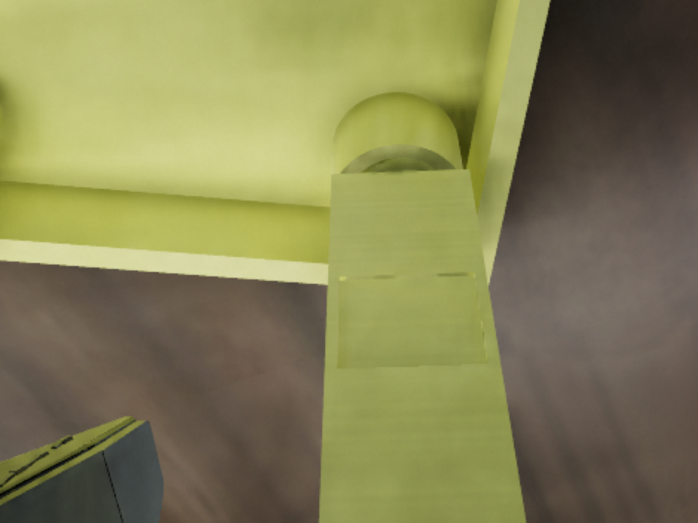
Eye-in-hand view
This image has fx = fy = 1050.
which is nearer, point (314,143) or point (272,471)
point (314,143)
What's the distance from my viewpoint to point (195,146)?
265 millimeters
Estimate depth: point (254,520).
356 millimeters
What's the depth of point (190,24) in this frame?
246 millimeters
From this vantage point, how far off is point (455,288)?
194 millimeters
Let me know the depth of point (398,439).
163 millimeters
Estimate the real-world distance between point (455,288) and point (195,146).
98 millimeters
